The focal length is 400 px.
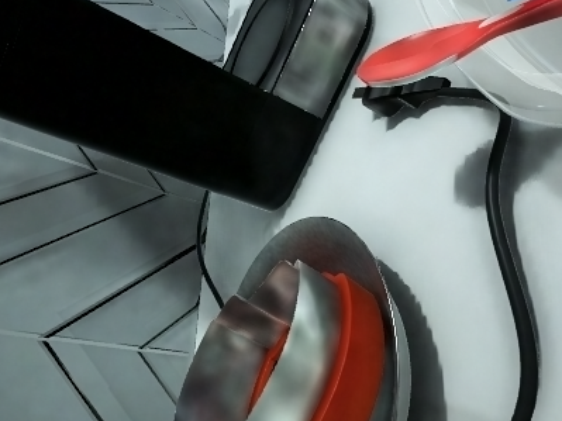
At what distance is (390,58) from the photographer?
5.05 inches

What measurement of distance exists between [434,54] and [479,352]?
0.10 metres

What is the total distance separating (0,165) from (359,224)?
29.1cm

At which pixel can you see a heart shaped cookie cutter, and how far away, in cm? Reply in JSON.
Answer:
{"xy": [321, 389], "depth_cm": 14.0}

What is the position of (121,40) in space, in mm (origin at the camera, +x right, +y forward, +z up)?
(-80, 205, 86)

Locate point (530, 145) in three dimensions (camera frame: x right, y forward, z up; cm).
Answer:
(8.9, 13.7, 2.3)

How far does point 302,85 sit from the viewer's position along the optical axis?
0.801ft

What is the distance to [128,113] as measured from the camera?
22.0 cm

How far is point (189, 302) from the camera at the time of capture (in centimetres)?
35.8

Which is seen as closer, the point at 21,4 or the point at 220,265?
the point at 21,4

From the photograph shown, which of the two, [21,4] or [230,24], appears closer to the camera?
[21,4]

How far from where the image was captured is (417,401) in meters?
0.15

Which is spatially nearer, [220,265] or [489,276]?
[489,276]

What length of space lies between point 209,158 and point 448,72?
140mm

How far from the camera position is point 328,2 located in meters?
0.23

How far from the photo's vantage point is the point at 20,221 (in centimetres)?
31.6

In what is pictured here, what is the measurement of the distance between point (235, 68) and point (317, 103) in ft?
0.36

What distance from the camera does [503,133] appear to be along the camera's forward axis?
13.6cm
